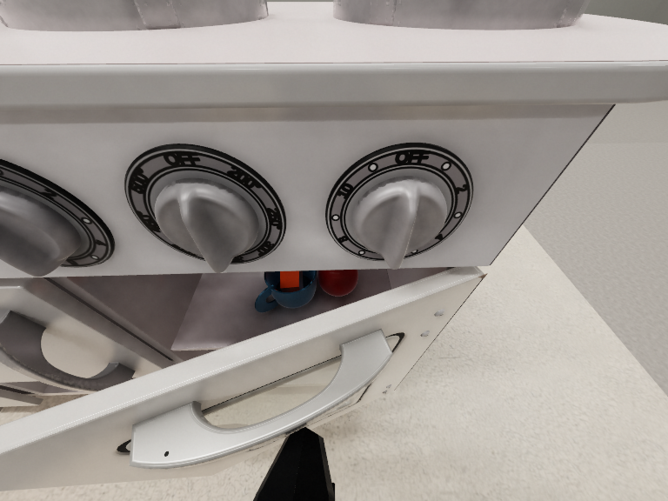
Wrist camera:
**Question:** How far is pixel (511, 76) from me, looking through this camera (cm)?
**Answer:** 6.0 centimetres

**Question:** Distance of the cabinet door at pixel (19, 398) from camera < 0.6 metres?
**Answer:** yes

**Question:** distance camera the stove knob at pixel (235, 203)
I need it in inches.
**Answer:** 3.4 inches

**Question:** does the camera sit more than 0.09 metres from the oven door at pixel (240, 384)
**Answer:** yes

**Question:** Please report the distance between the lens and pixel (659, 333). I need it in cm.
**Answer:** 51.8 centimetres

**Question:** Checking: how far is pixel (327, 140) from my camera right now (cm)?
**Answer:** 7.8 centimetres

